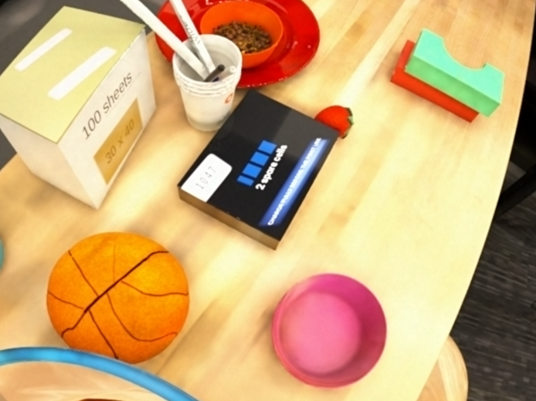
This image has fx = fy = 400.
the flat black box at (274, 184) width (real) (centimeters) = 13.1
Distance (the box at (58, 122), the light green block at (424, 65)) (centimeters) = 48.3
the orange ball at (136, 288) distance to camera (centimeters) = 32.3
